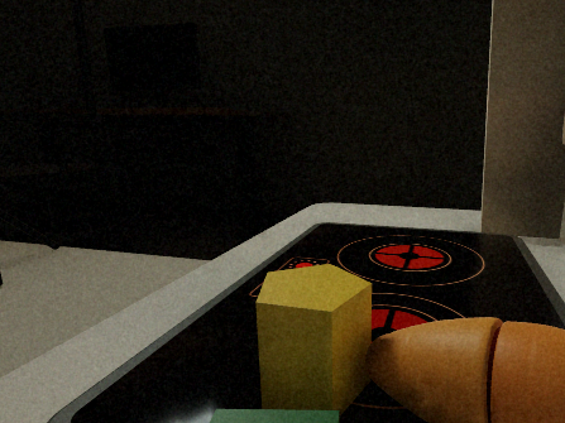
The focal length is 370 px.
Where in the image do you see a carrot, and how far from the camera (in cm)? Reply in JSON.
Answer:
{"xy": [441, 388], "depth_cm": 9.6}

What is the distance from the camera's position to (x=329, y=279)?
0.436 ft

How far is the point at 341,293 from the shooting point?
121mm

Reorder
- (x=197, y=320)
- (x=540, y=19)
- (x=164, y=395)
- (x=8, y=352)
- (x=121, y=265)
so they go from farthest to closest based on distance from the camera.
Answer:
(x=121, y=265) > (x=8, y=352) > (x=540, y=19) > (x=197, y=320) > (x=164, y=395)

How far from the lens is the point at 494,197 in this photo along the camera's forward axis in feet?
1.000

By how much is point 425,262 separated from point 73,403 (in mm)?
202

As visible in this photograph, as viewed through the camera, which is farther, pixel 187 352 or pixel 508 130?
pixel 508 130

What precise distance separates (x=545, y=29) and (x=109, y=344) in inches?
14.38

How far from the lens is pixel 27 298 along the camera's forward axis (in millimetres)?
568

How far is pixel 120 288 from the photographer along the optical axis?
57.6 cm

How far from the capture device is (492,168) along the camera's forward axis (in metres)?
0.301

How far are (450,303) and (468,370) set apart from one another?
0.344 feet

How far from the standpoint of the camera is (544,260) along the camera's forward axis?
0.243 metres

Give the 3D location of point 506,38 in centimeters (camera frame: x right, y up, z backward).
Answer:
(18.8, 14.6, -27.5)

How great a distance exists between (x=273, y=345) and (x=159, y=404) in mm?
49

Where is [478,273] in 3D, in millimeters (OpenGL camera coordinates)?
(131, -41, -223)

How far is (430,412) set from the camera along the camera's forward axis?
10.0 cm

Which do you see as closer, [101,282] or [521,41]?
[521,41]
